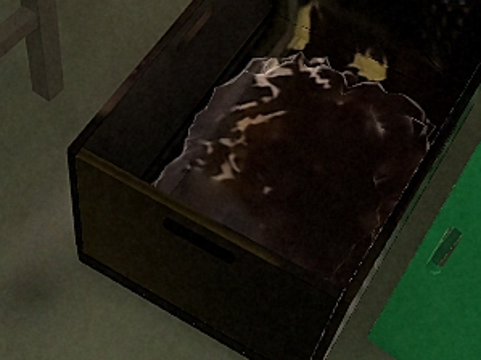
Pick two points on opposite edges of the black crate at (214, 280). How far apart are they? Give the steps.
Actual size ≈ 40.2 cm
Edge pixels: (158, 40), (422, 193)
Size in pixels = sqrt((422 - 158)^2 + (193 - 40)^2) = 305 px
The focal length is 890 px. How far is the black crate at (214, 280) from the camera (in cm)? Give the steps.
Distance = focal length * actual size / size in pixels = 890 * 40.2 / 305 = 117.3 cm
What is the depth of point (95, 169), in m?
1.11
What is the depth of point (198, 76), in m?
1.40
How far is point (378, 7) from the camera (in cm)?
142.7
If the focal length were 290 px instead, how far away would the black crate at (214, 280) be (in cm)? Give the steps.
Distance = focal length * actual size / size in pixels = 290 * 40.2 / 305 = 38.2 cm
